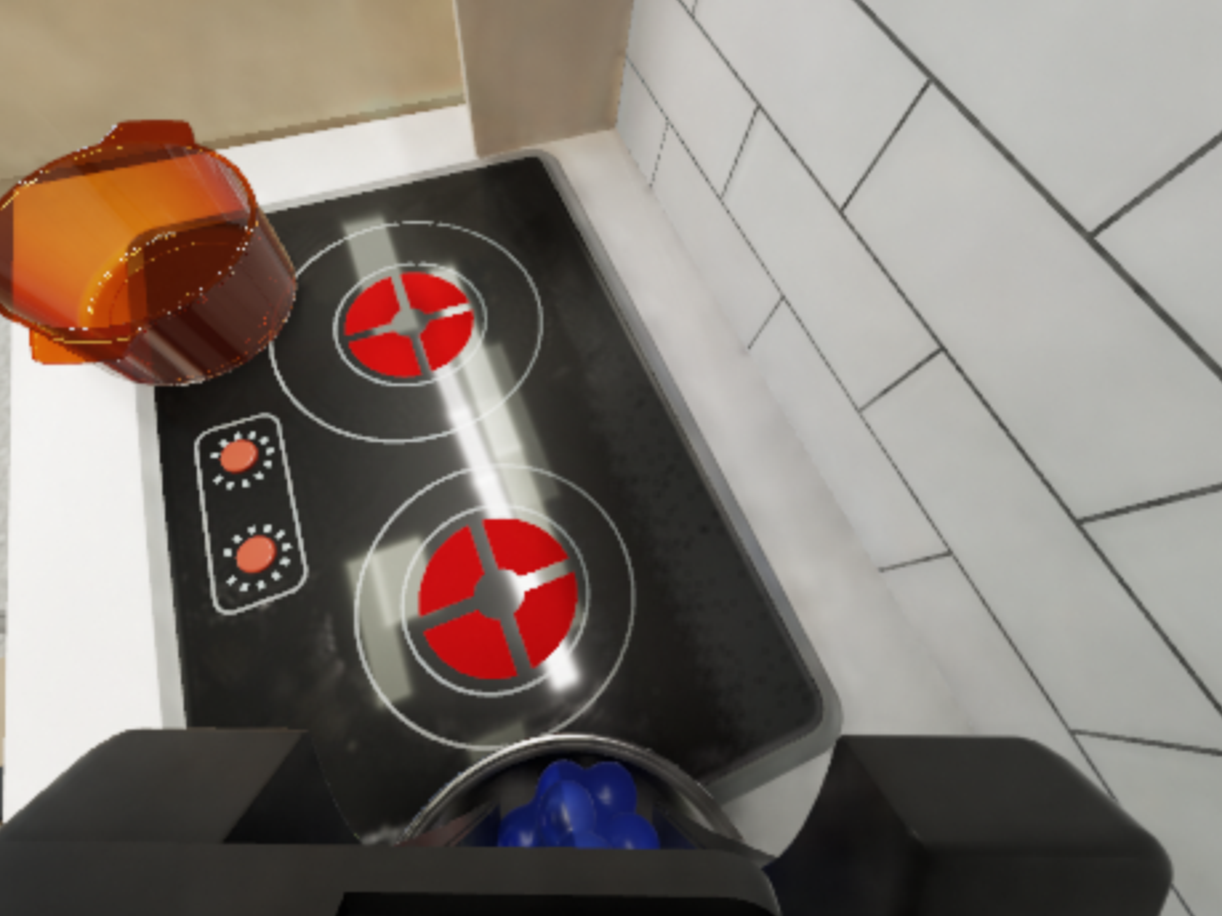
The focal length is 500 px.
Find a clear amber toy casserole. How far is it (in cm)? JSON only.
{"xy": [121, 264], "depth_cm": 20.2}
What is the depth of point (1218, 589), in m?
0.094
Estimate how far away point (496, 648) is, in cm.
15.8
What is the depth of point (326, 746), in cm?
14.5
